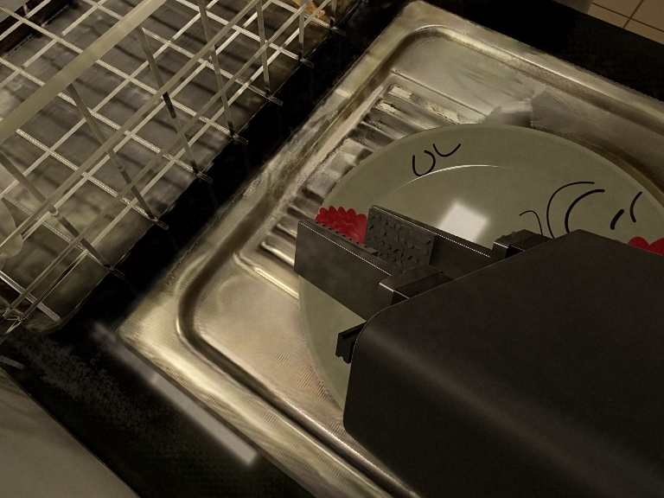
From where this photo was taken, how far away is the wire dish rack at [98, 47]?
Around 9.6 inches.
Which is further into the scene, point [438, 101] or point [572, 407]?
Point [438, 101].
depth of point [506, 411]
Around 4.5 inches.
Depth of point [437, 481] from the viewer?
Around 5.1 inches.
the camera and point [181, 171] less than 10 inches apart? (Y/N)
N.
